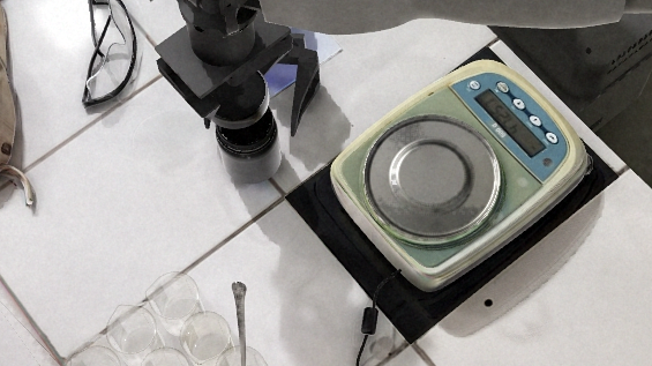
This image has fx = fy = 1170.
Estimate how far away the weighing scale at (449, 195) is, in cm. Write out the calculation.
True size ≈ 13.6 cm
Edges: (363, 177), (500, 177)
Size in pixels = 500 - 363 = 137 px
Distance from the camera = focal length * true size / size in pixels = 1170 * 13.6 / 137 = 116.1 cm
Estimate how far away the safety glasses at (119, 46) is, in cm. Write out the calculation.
True size ≈ 4.8 cm
Edges: (93, 45), (137, 48)
Size in pixels = sqrt((137 - 93)^2 + (48 - 45)^2) = 44 px
Distance from the camera = focal length * true size / size in pixels = 1170 * 4.8 / 44 = 127.6 cm
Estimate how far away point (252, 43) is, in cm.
101.9
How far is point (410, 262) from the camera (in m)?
1.151
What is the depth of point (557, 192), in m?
1.183
